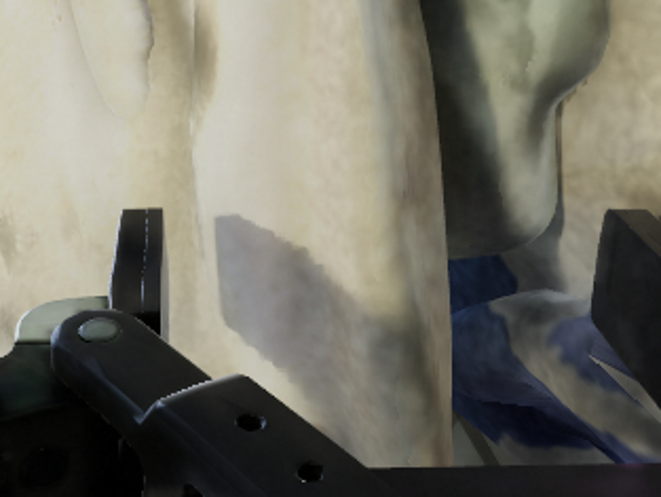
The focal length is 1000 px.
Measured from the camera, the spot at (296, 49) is 6 in away.
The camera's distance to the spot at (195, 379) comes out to 4 in.
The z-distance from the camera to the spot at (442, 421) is 7 in.
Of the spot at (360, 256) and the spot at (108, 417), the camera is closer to the spot at (108, 417).
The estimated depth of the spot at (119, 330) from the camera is 5 in.
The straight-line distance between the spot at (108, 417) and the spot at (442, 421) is 3 in.
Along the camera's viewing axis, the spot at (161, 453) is 4 in out.
